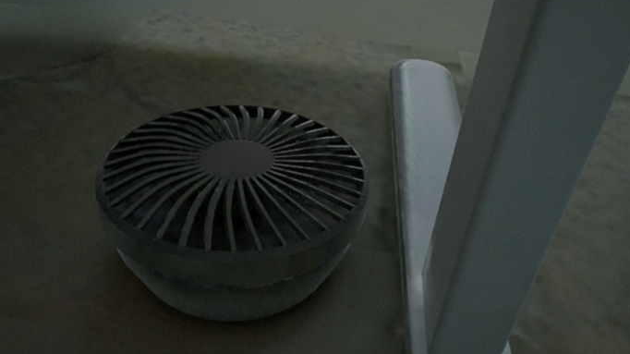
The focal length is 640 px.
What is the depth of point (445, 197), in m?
0.424
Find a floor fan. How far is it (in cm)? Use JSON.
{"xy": [284, 196], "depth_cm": 45.4}
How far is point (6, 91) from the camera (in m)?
0.664
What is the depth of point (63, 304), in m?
0.475
